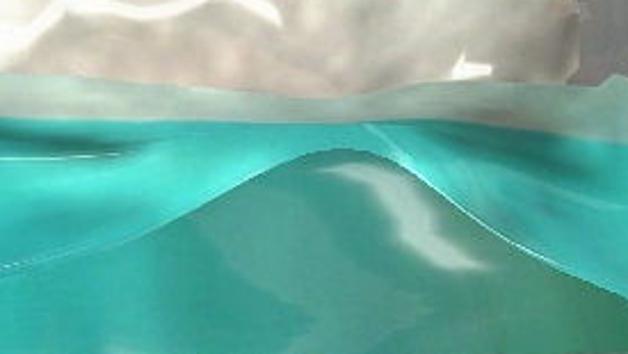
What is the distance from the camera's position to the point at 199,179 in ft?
0.507

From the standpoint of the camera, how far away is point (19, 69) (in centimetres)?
13.6

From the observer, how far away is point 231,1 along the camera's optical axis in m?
0.136

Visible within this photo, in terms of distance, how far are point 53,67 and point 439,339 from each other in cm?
6.1

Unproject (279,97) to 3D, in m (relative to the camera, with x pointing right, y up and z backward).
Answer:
(-0.004, 0.009, -0.143)

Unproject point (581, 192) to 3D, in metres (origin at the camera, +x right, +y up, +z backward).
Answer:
(0.032, -0.002, -0.165)

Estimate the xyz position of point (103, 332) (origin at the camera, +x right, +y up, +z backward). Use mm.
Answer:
(-25, -18, -158)

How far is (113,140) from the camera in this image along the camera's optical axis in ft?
0.488

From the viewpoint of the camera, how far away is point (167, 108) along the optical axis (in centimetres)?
14.2

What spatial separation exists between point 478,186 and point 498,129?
0.012m

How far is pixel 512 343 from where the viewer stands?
16.9 cm

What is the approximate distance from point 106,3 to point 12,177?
2.6cm

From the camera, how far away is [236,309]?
0.161m

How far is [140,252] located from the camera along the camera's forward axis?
6.21 inches

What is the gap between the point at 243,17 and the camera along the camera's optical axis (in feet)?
0.448
